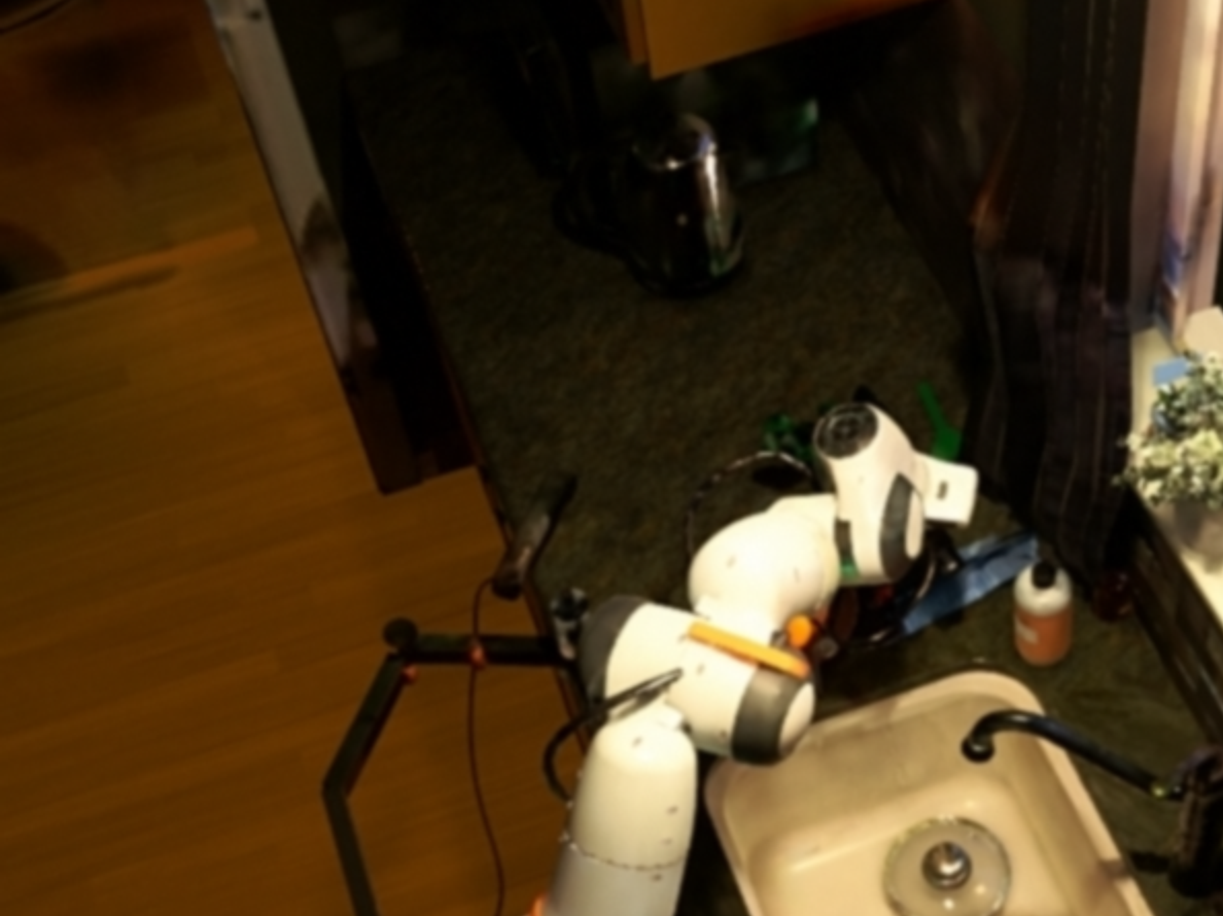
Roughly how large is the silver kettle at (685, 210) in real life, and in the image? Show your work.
Actual size ≈ 25.1 cm
Endpoints: (612, 140), (745, 267)
Size in the image = √((745 − 612)² + (267 − 140)²) = 184 px
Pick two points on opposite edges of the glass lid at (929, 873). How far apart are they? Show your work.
Actual size ≈ 15.2 cm
Endpoints: (883, 873), (1010, 873)
Size in the image = 1010 − 883 = 127 px
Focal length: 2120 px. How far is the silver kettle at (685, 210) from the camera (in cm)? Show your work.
Distance from the camera = focal length × actual size ÷ size in the image = 2120 × 25.1 ÷ 184 = 289.2 cm
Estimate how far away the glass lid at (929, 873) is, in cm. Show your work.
Distance from the camera = focal length × actual size ÷ size in the image = 2120 × 15.2 ÷ 127 = 253.7 cm
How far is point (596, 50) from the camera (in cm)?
270.4
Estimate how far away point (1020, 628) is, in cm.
242.8
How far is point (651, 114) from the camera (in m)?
2.812
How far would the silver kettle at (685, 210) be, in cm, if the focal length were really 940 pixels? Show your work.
Distance from the camera = focal length × actual size ÷ size in the image = 940 × 25.1 ÷ 184 = 128.2 cm
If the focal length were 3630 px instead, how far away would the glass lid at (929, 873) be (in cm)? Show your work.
Distance from the camera = focal length × actual size ÷ size in the image = 3630 × 15.2 ÷ 127 = 434.5 cm
